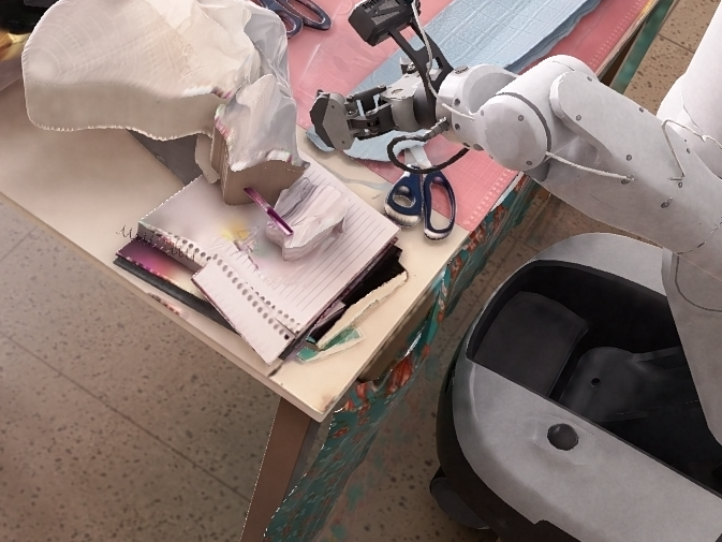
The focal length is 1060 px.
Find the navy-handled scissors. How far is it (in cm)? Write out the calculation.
Position in the image: (401, 216)
Endpoints: (394, 184), (455, 216)
Apparent size = sqrt((455 - 394)**2 + (216 - 184)**2) = 69 px
Real size ~ 8.5 cm
Depth = focal length * real size / apparent size = 1060 * 8.5 / 69 = 130.6 cm
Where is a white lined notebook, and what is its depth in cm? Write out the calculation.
Position in the image: (209, 260)
Endpoints: (183, 189), (341, 308)
Apparent size = sqrt((341 - 183)**2 + (308 - 189)**2) = 198 px
Real size ~ 22.9 cm
Depth = focal length * real size / apparent size = 1060 * 22.9 / 198 = 122.6 cm
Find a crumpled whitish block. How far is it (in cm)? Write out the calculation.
Position in the image: (293, 206)
Endpoints: (271, 240), (341, 191)
Apparent size = sqrt((341 - 271)**2 + (240 - 191)**2) = 85 px
Real size ~ 10.0 cm
Depth = focal length * real size / apparent size = 1060 * 10.0 / 85 = 124.7 cm
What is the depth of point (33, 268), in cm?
207.4
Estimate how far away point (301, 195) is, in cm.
123.1
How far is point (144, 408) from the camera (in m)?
1.951
